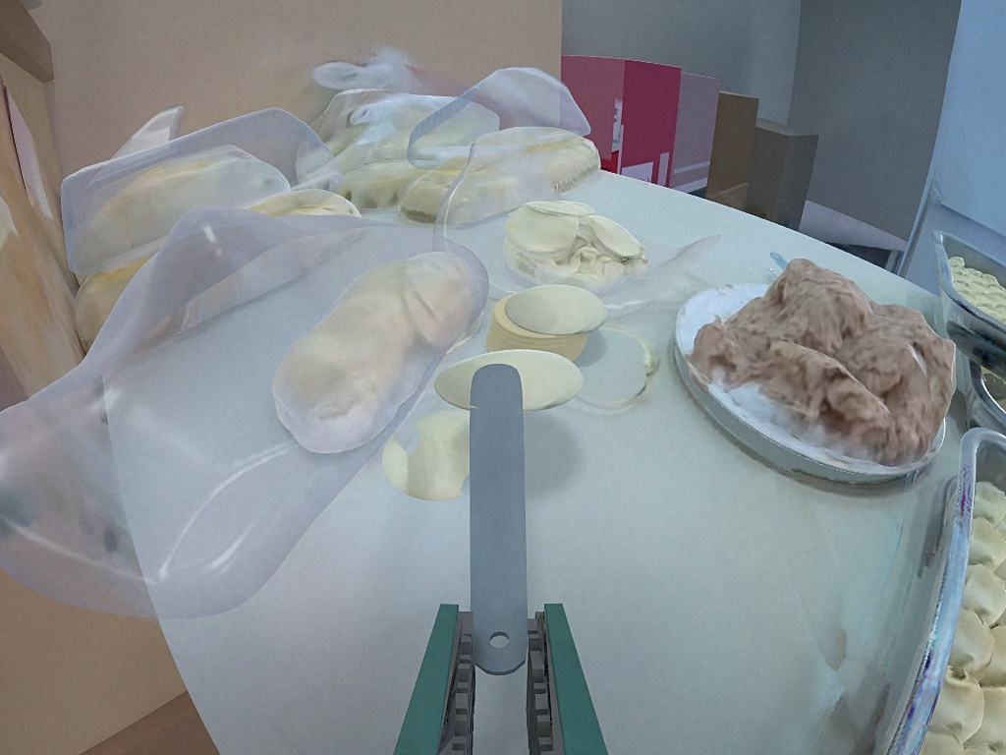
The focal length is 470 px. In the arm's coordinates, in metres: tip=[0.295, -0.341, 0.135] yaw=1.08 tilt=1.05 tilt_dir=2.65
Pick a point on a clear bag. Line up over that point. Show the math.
Clear bag: pixel (187, 402)
Where the gripper would land: (503, 713)
Error right in the image ~ -0.147 m
Error up in the image ~ 0.102 m
Image right, in the arm's axes = (cos(yaw), sin(yaw)) = (cos(1.08), sin(1.08)) = (0.471, 0.882)
Image up, in the arm's axes = (-sin(yaw), cos(yaw)) = (-0.882, 0.471)
Move = error right * image right + error up * image up = -0.147 * (0.471, 0.882) + 0.102 * (-0.882, 0.471) = (-0.159, -0.082) m
Goal = tip + move = (0.295, -0.341) + (-0.159, -0.082) = (0.136, -0.423) m
Length of the move = sqrt((-0.159)**2 + (-0.082)**2) = 0.179 m
Lined up before moving (within 0.02 m)? 0.179 >= 0.02, so no
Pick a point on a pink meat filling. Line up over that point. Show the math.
Pink meat filling: pixel (794, 349)
Where the gripper would land: (503, 713)
Error right in the image ~ 0.181 m
Error up in the image ~ 0.174 m
Image right, in the arm's axes = (cos(yaw), sin(yaw)) = (cos(1.08), sin(1.08)) = (0.471, 0.882)
Image up, in the arm's axes = (-sin(yaw), cos(yaw)) = (-0.882, 0.471)
Move = error right * image right + error up * image up = 0.181 * (0.471, 0.882) + 0.174 * (-0.882, 0.471) = (-0.068, 0.242) m
Goal = tip + move = (0.295, -0.341) + (-0.068, 0.242) = (0.227, -0.099) m
Length of the move = sqrt((-0.068)**2 + 0.242**2) = 0.251 m
Lined up before moving (within 0.02 m)? 0.251 >= 0.02, so no
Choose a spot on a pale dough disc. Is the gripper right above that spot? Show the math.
Pale dough disc: pixel (538, 374)
Where the gripper would land: (503, 713)
Error right in the image ~ 0.018 m
Error up in the image ~ 0.143 m
Image right, in the arm's axes = (cos(yaw), sin(yaw)) = (cos(1.08), sin(1.08)) = (0.471, 0.882)
Image up, in the arm's axes = (-sin(yaw), cos(yaw)) = (-0.882, 0.471)
Move = error right * image right + error up * image up = 0.018 * (0.471, 0.882) + 0.143 * (-0.882, 0.471) = (-0.118, 0.083) m
Goal = tip + move = (0.295, -0.341) + (-0.118, 0.083) = (0.177, -0.258) m
Length of the move = sqrt((-0.118)**2 + 0.083**2) = 0.144 m
Lined up (within 0.02 m)? 0.144 >= 0.02, so no
